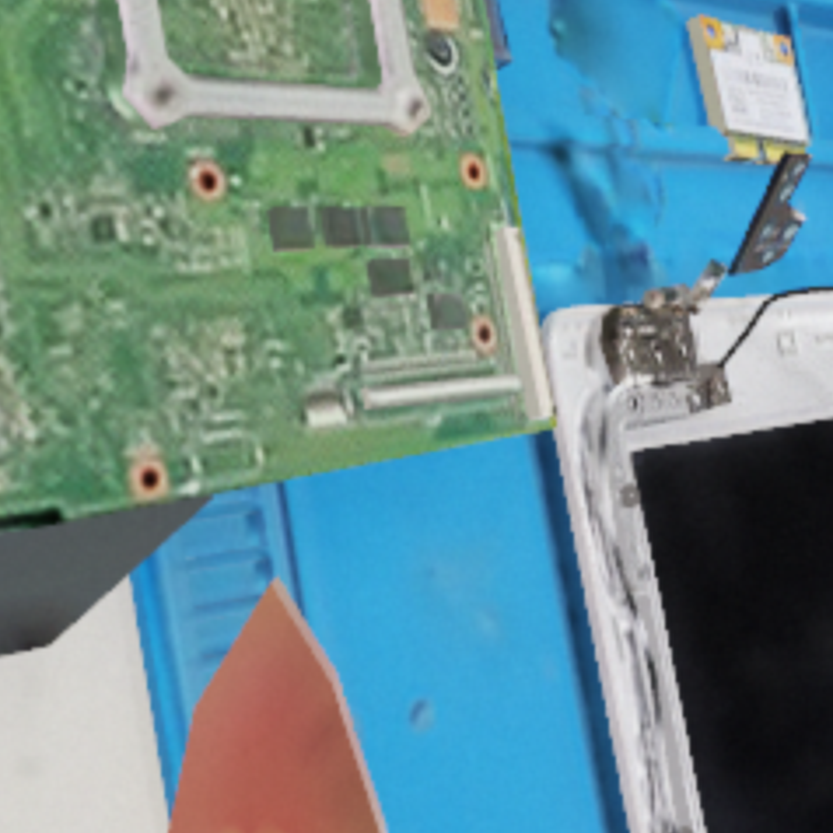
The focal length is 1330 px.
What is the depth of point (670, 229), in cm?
25.9
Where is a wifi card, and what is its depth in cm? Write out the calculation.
Position in the image: (768, 96)
Endpoints: (736, 25), (767, 164)
Span in pixels = √((767 − 736)² + (164 − 25)²) = 142 px
Real span ≈ 3.0 cm
Distance from the camera = focal length × real span / span in pixels = 1330 × 3.0 / 142 = 28.1 cm
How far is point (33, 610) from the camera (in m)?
0.154
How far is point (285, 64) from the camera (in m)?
0.178
